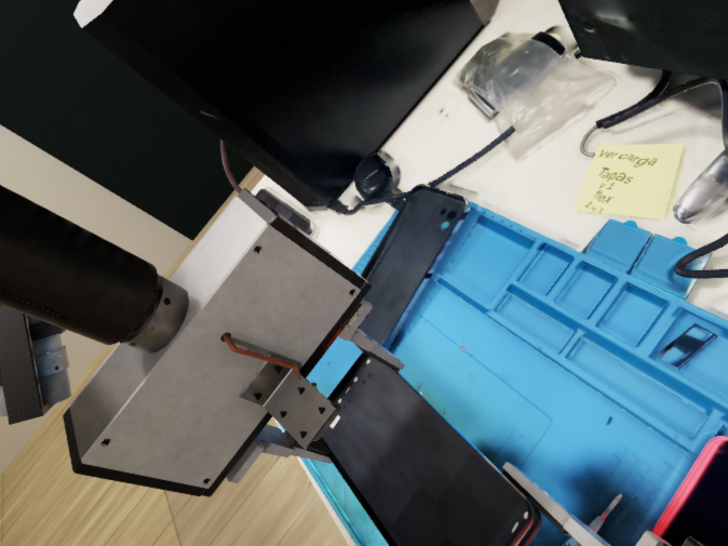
The camera is separated from the small dark rectangular plate by 36 cm.
A grasp on the yellow sticky note requires a jaw opening of about 7 cm.
The estimated depth of the yellow sticky note from the camera is 45 cm.
